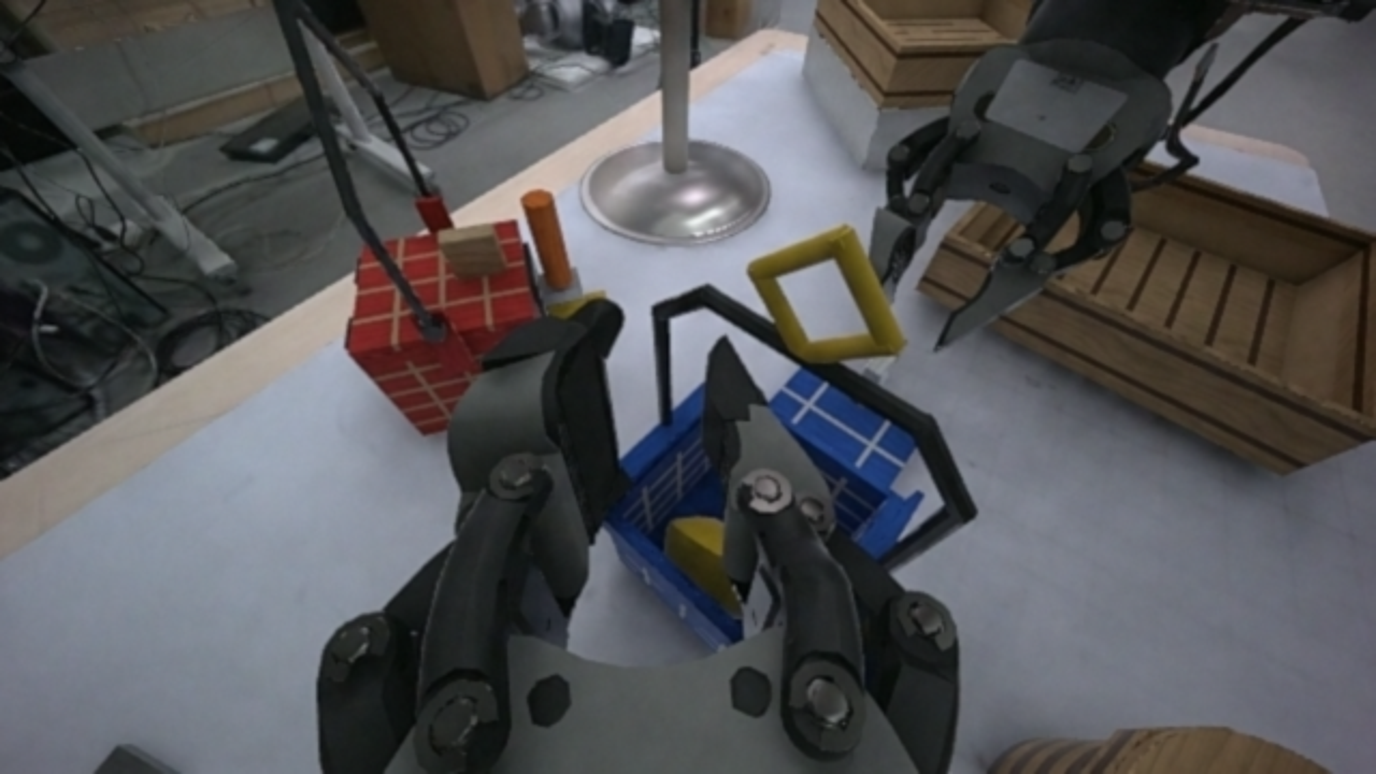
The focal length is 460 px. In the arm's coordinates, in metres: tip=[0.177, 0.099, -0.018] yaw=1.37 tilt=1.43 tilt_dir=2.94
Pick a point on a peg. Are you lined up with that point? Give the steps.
Peg: pixel (555, 248)
Where the gripper would land if it went straight down: (667, 419)
Error right in the image ≈ -0.047 m
Error up in the image ≈ 0.086 m
Image right, in the arm's axes = (cos(yaw), sin(yaw)) = (cos(1.37), sin(1.37)) = (0.199, 0.980)
Image up, in the arm's axes = (-sin(yaw), cos(yaw)) = (-0.980, 0.199)
Move = error right × image right + error up × image up = -0.047 × (0.199, 0.980) + 0.086 × (-0.980, 0.199) = (-0.094, -0.029) m
New position = tip + move = (0.177, 0.099) + (-0.094, -0.029) = (0.083, 0.070) m
Length of the move = √((-0.094)² + (-0.029)²) = 0.098 m
Lined up (within 0.02 m)? 0.098 ≥ 0.02, so no
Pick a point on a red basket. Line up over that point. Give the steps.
Red basket: pixel (413, 314)
Where the gripper would land if it went straight down: (667, 419)
Error right in the image ≈ -0.092 m
Error up in the image ≈ 0.040 m
Image right, in the arm's axes = (cos(yaw), sin(yaw)) = (cos(1.37), sin(1.37)) = (0.199, 0.980)
Image up, in the arm's axes = (-sin(yaw), cos(yaw)) = (-0.980, 0.199)
Move = error right × image right + error up × image up = -0.092 × (0.199, 0.980) + 0.040 × (-0.980, 0.199) = (-0.058, -0.082) m
New position = tip + move = (0.177, 0.099) + (-0.058, -0.082) = (0.119, 0.017) m
Length of the move = √((-0.058)² + (-0.082)²) = 0.100 m
Lined up before the move (within 0.02 m)? 0.100 ≥ 0.02, so no
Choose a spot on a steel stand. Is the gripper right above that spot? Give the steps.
Steel stand: pixel (624, 194)
Where the gripper would land if it went straight down: (667, 419)
Error right in the image ≈ -0.031 m
Error up in the image ≈ 0.231 m
Image right, in the arm's axes = (cos(yaw), sin(yaw)) = (cos(1.37), sin(1.37)) = (0.199, 0.980)
Image up, in the arm's axes = (-sin(yaw), cos(yaw)) = (-0.980, 0.199)
Move = error right × image right + error up × image up = -0.031 × (0.199, 0.980) + 0.231 × (-0.980, 0.199) = (-0.233, 0.016) m
New position = tip + move = (0.177, 0.099) + (-0.233, 0.016) = (-0.056, 0.115) m
Length of the move = √((-0.233)² + 0.016²) = 0.234 m
Lined up (within 0.02 m)? 0.234 ≥ 0.02, so no
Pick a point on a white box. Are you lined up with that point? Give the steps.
White box: pixel (854, 127)
Where the gripper would land if it went straight down: (667, 419)
Error right in the image ≈ 0.158 m
Error up in the image ≈ 0.313 m
Image right, in the arm's axes = (cos(yaw), sin(yaw)) = (cos(1.37), sin(1.37)) = (0.199, 0.980)
Image up, in the arm's axes = (-sin(yaw), cos(yaw)) = (-0.980, 0.199)
Move = error right × image right + error up × image up = 0.158 × (0.199, 0.980) + 0.313 × (-0.980, 0.199) = (-0.275, 0.217) m
New position = tip + move = (0.177, 0.099) + (-0.275, 0.217) = (-0.098, 0.316) m
Length of the move = √((-0.275)² + 0.217²) = 0.350 m
Lined up (within 0.02 m)? 0.350 ≥ 0.02, so no
